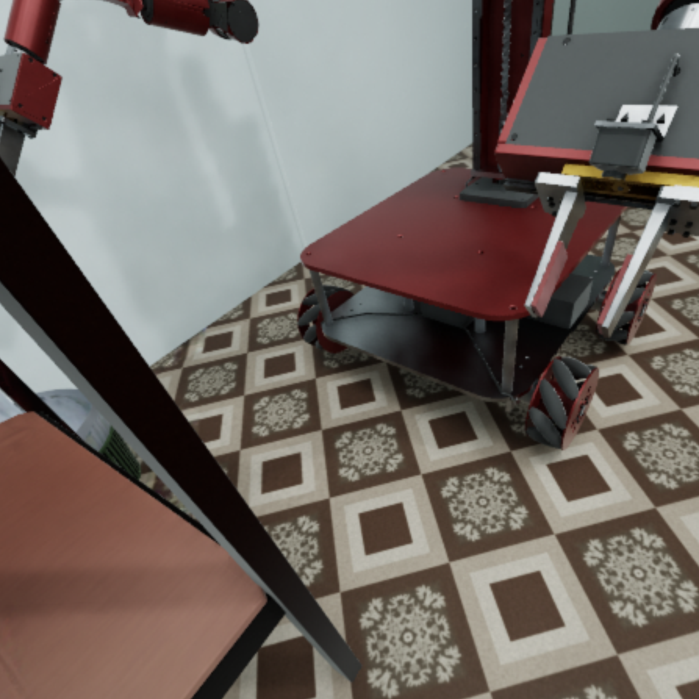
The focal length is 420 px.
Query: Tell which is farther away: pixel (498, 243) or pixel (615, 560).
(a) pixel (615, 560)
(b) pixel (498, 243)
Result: b
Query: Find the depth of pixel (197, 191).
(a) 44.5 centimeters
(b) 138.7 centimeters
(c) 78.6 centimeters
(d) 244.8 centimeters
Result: b
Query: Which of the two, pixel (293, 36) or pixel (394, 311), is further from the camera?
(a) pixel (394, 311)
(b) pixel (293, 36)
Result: b
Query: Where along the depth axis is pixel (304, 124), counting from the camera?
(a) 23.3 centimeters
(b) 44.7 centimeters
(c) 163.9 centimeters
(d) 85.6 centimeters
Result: c
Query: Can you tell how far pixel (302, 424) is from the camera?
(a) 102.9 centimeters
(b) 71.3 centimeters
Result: a
